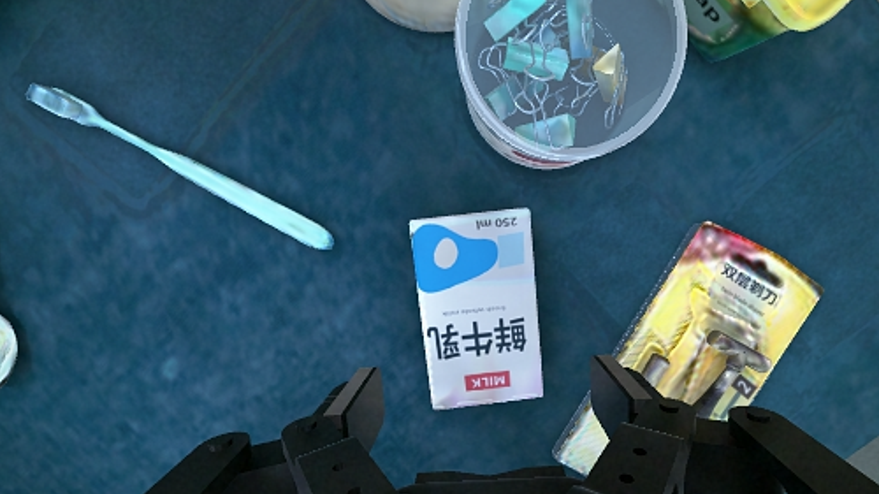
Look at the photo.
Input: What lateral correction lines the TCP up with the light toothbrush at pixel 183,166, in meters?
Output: Should be 0.178 meters to the left.
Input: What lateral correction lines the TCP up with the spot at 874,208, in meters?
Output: Should be 0.245 meters to the right.
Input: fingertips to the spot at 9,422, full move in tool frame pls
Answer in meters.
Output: Shift 0.315 meters to the left, 0.076 meters down and 0.103 meters forward.
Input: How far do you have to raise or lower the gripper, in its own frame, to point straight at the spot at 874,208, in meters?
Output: The TCP, moving up or down in the tool frame to center on the spot at 874,208, needs to go 0.066 meters up.
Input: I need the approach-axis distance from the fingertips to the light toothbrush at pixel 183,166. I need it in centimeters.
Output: Still 9.8 centimeters.
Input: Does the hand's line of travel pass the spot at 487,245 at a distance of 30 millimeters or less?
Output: No.
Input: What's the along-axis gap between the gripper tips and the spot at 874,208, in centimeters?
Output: The spot at 874,208: 10.8 centimeters.
